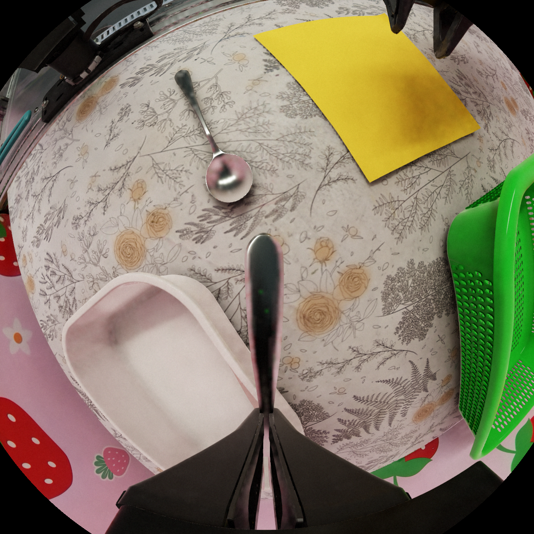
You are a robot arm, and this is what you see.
> Given the gripper's current pointing direction, how far ahead of the fingertips is the yellow napkin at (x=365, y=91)?
A: 0.019 meters
B: 0.010 meters
C: 0.061 meters
D: 0.034 meters
C: 0.061 meters
> Given the gripper's current pointing direction, how far ahead of the fingertips is the green plastic basket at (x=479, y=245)?
A: 0.039 meters
B: 0.023 meters
B: 0.023 meters
> Given the gripper's current pointing direction, how far ahead of the fingertips is the silver spoon?
A: 0.040 meters
B: 0.078 meters
C: 0.010 meters
D: 0.020 meters
B: 0.078 meters
